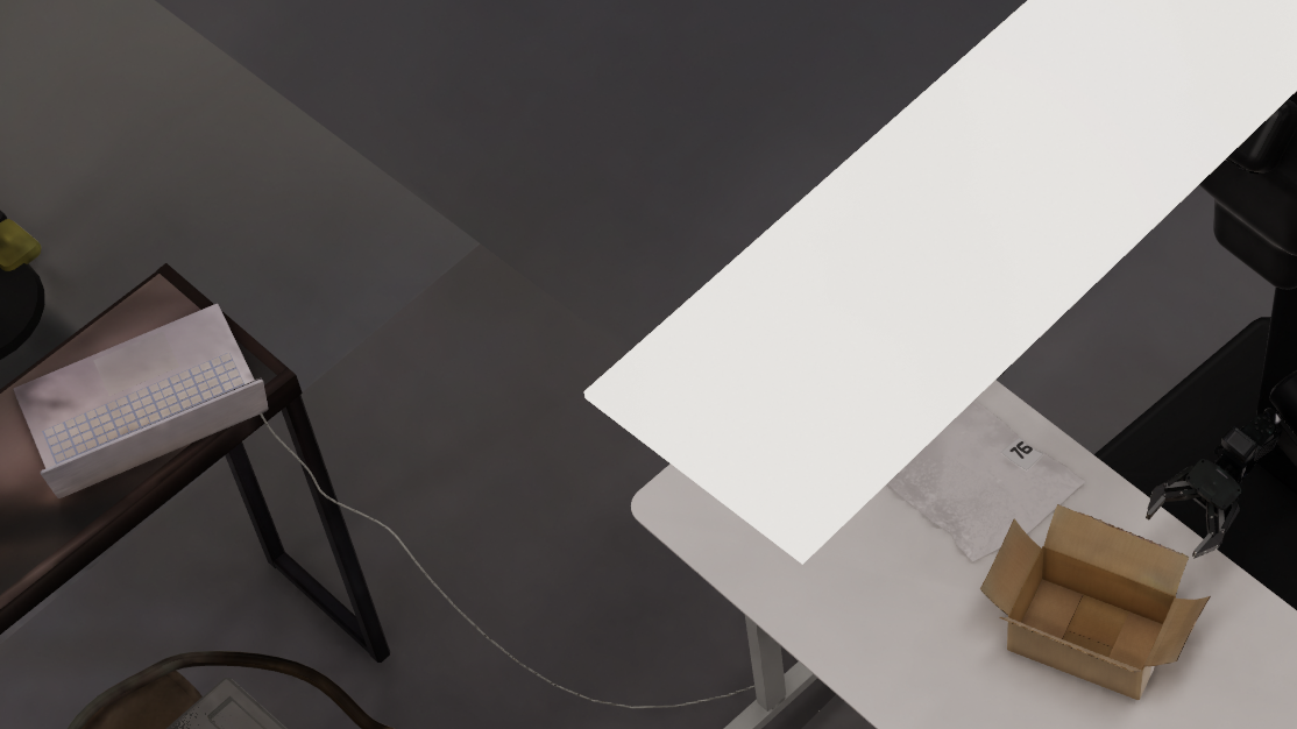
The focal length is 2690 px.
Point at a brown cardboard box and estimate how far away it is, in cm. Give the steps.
Position in the image: (1092, 571)
Edge pixels: (994, 560), (1187, 639)
Apparent size = √((1187 - 994)² + (639 - 560)²) = 209 px
Actual size ≈ 31.5 cm
Depth = focal length × actual size / apparent size = 2690 × 31.5 / 209 = 405.4 cm
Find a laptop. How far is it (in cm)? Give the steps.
Position in the image: (92, 419)
Edge pixels: (36, 443), (243, 356)
Apparent size = √((243 - 36)² + (443 - 356)²) = 225 px
Actual size ≈ 35.9 cm
Depth = focal length × actual size / apparent size = 2690 × 35.9 / 225 = 429.2 cm
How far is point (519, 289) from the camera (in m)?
5.668
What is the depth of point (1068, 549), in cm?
416.7
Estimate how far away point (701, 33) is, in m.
6.052
